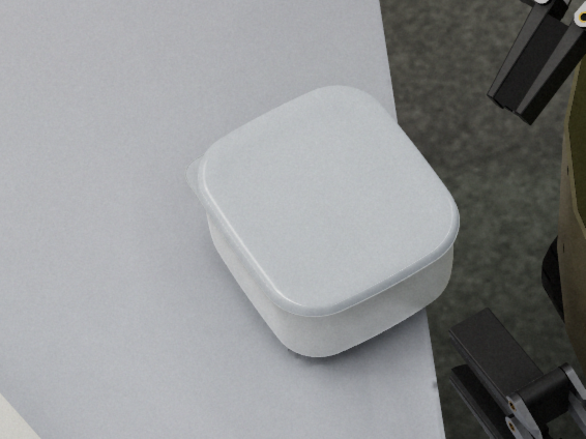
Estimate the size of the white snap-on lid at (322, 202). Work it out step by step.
Actual span ≈ 11.5 cm
Edges: (239, 259), (412, 142)
Apparent span = √((412 - 239)² + (259 - 142)²) = 209 px
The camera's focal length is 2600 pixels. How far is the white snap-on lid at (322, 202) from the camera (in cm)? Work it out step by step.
Distance = focal length · actual span / apparent span = 2600 · 11.5 / 209 = 143.1 cm
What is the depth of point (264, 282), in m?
1.345
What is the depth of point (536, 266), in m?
2.147
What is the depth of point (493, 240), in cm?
216.4
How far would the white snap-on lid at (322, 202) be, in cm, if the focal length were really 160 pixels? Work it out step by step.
Distance = focal length · actual span / apparent span = 160 · 11.5 / 209 = 8.8 cm
